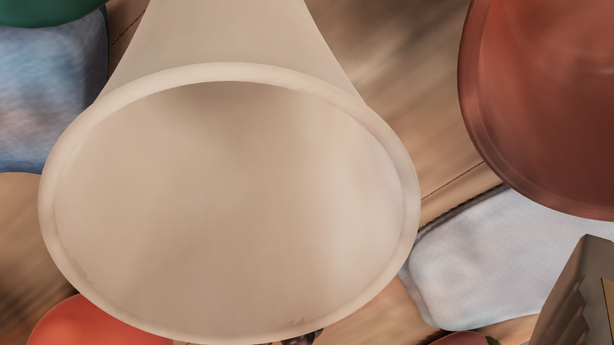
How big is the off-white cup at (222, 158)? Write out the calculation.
Physical size: about 8.3 cm
Edge pixels: (56, 265), (348, 78)
Apparent size = sqrt((348 - 56)^2 + (265 - 78)^2) = 347 px
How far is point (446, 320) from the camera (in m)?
0.35
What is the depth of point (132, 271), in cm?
18.1
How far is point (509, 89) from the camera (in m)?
0.23
